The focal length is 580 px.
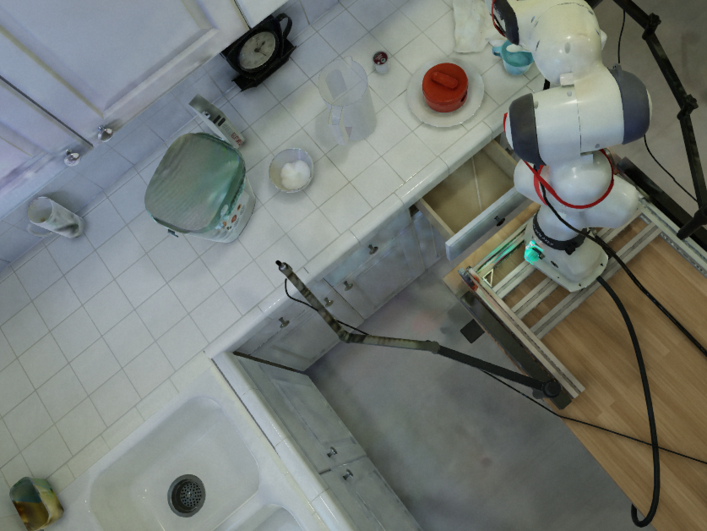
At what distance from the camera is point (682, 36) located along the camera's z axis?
250.0 centimetres

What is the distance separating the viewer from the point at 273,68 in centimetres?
171.1

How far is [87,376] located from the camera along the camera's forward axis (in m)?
1.592

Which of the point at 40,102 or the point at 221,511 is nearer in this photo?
the point at 40,102

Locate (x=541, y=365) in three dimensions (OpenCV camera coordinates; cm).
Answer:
(48.7, 25.9, 149.8)

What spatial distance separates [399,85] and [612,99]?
87.4 cm

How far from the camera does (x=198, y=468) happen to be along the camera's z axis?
65.95 inches

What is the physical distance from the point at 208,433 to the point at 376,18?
4.261 feet

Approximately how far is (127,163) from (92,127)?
1.972ft

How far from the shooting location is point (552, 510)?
213.5 cm

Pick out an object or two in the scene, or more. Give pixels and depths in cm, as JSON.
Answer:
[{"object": "bowl", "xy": [290, 172], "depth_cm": 161.1}, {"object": "green-lidded container", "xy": [205, 205], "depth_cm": 140.7}, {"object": "carton box", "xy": [219, 123], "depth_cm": 154.8}, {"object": "red lidded container", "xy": [448, 95], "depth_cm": 153.1}]

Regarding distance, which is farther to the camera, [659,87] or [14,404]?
[659,87]

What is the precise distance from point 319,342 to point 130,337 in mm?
726

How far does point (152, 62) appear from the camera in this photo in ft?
3.603

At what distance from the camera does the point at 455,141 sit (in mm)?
1570

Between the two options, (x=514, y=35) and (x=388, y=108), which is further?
(x=388, y=108)

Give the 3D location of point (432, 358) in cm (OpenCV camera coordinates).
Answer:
(31.9, 37.3, 235.3)

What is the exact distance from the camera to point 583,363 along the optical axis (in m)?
1.480
